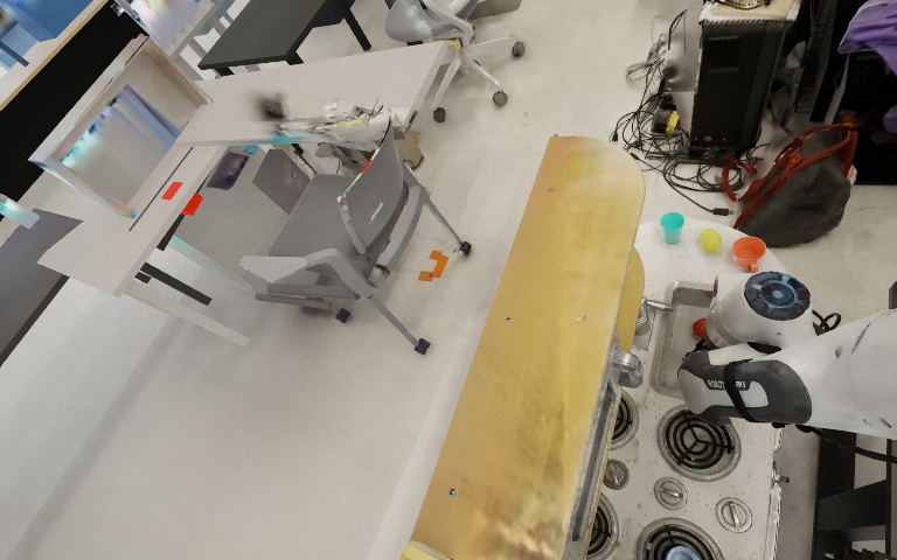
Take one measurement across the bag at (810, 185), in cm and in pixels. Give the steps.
Actual span: about 23.2 cm
Edge pixels: (773, 165), (845, 204)
Span in the image = sqrt((845 - 773)^2 + (204 - 165)^2) = 82 px
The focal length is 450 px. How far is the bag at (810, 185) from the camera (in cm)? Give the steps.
Distance = focal length * actual span / span in the image = 450 * 23.2 / 82 = 127.3 cm
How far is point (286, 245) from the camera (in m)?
1.593
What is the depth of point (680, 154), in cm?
177.6
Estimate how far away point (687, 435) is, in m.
0.826
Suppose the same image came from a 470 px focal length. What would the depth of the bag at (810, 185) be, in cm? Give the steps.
Distance = focal length * actual span / span in the image = 470 * 23.2 / 82 = 133.0 cm
